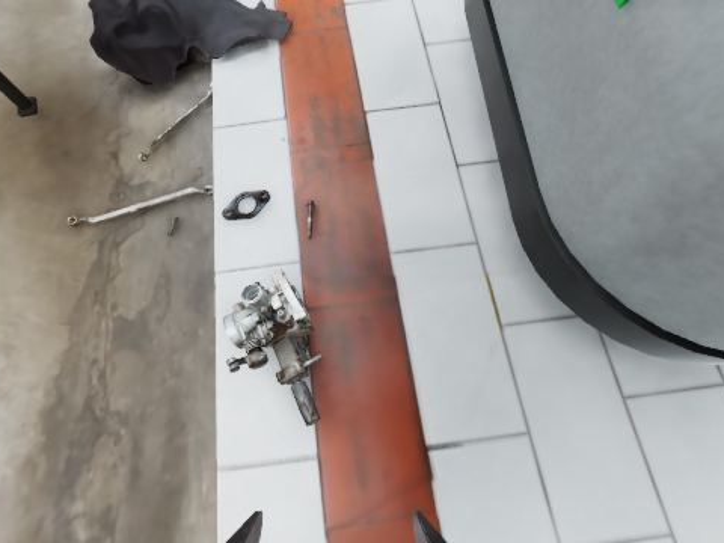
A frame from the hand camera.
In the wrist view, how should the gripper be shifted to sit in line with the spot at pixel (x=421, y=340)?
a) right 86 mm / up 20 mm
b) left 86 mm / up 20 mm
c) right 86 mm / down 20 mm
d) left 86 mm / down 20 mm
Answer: a)
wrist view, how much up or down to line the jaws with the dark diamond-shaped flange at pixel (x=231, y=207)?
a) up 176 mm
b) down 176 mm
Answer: a)
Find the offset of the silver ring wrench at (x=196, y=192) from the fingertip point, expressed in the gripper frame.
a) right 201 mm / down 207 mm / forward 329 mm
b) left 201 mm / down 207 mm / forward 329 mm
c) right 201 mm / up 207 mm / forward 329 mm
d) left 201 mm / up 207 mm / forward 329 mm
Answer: d)
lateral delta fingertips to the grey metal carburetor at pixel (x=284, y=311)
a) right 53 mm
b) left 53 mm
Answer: b)
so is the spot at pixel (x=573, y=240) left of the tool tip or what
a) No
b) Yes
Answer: a)
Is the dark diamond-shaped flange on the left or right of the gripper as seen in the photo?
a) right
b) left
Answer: b)
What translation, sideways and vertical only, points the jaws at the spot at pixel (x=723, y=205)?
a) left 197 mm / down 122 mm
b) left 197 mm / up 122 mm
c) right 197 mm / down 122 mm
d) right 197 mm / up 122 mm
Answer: d)
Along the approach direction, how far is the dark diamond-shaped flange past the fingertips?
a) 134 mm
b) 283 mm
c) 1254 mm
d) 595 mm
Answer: b)
